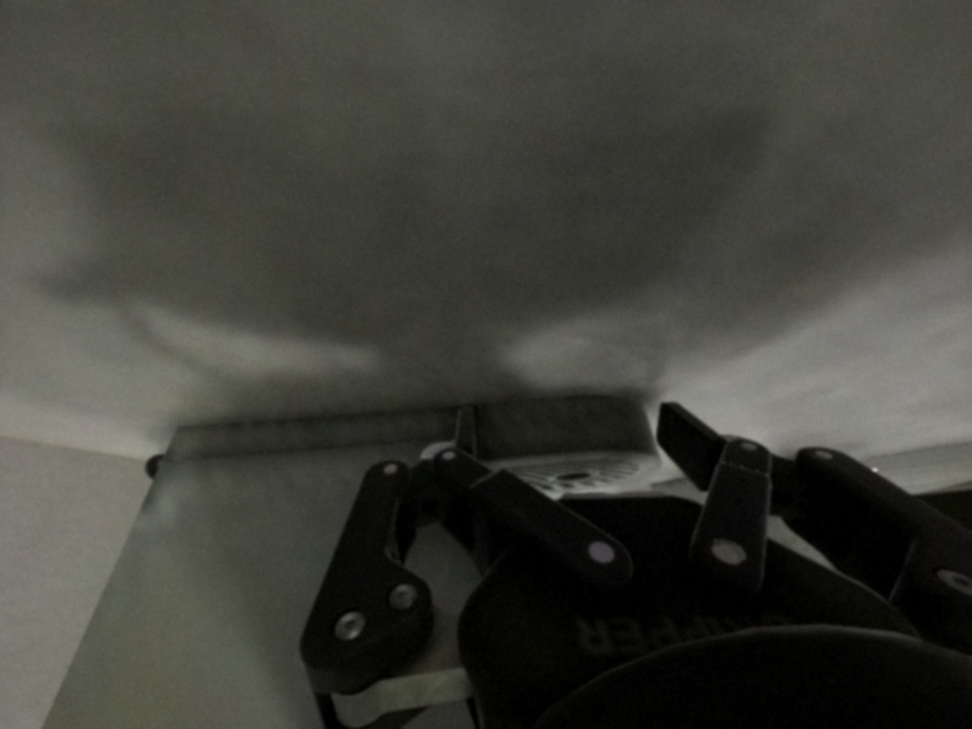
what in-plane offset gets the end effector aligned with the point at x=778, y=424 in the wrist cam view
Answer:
16.4 cm right, 3.6 cm down
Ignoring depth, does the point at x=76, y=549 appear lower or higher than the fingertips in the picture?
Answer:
lower
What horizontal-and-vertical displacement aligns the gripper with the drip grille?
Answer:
4.2 cm right, 4.1 cm down
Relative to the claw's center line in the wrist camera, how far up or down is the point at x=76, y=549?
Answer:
15.5 cm down
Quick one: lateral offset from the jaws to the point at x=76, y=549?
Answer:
37.6 cm left
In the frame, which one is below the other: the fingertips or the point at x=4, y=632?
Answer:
the point at x=4, y=632
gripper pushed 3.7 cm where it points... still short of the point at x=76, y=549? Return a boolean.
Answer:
true
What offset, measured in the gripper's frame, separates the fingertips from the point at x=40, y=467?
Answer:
40.0 cm left, 8.7 cm down, 7.4 cm forward
